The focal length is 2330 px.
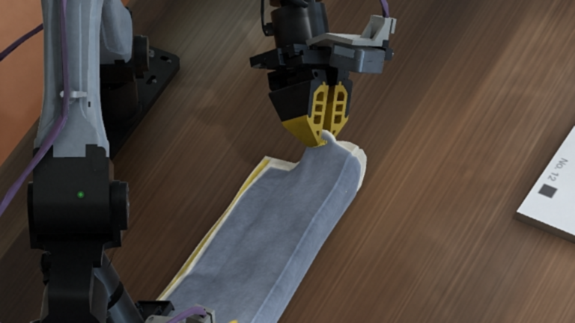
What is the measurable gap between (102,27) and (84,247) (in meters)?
0.296

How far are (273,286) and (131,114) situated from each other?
31.5 centimetres

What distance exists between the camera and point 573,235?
2.343 metres

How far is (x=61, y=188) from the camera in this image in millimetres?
2012

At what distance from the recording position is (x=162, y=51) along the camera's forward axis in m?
2.521

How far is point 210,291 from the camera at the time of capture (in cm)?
228.0

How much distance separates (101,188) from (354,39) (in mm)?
391

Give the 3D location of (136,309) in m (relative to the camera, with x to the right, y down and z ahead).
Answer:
(-0.136, 0.134, 2.105)

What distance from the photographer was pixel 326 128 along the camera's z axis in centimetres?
236.0

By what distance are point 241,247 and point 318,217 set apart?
8.7 centimetres

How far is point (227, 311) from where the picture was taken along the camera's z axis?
2.237 m

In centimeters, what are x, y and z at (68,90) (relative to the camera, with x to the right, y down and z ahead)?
(-18.9, -6.1, 201.3)

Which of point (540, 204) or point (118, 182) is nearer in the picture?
point (118, 182)

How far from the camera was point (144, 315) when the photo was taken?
7.000 feet

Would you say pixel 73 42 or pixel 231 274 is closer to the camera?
pixel 73 42

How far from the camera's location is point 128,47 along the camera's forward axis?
91.27 inches

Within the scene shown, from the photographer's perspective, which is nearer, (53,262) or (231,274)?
(53,262)
